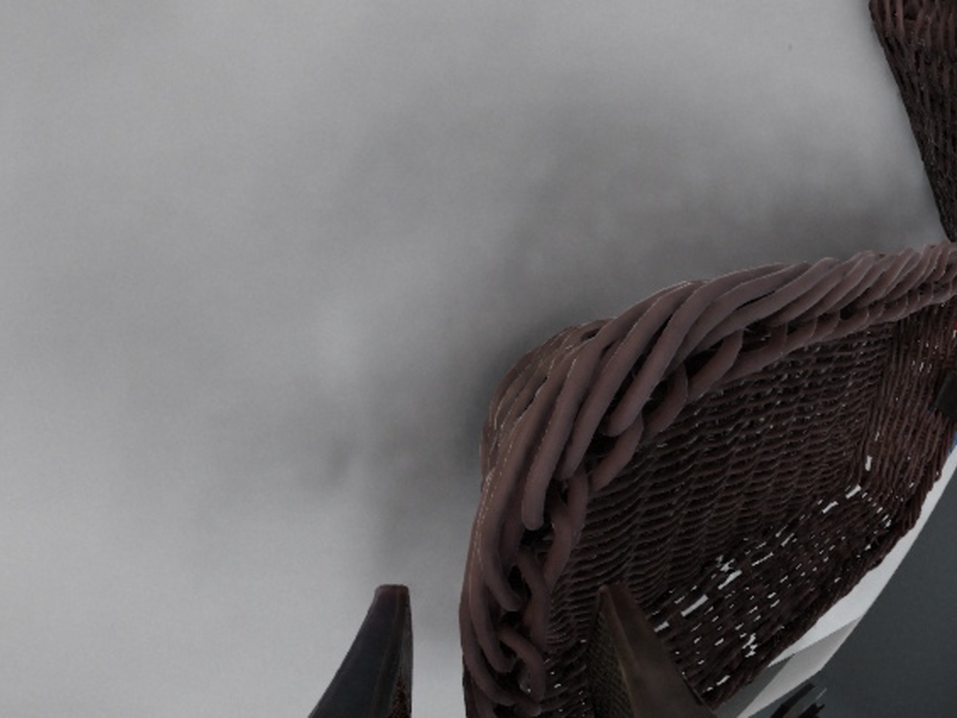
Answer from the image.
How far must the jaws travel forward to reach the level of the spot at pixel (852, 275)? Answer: 13 mm.
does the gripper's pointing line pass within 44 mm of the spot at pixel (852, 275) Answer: No.
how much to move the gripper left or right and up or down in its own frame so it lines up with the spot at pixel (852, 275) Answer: 67 mm to the right, 71 mm up.
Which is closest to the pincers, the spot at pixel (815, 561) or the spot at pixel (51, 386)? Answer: The spot at pixel (51, 386).
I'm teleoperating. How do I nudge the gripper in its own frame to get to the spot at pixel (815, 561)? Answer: 169 mm to the right, 104 mm down, 81 mm forward.
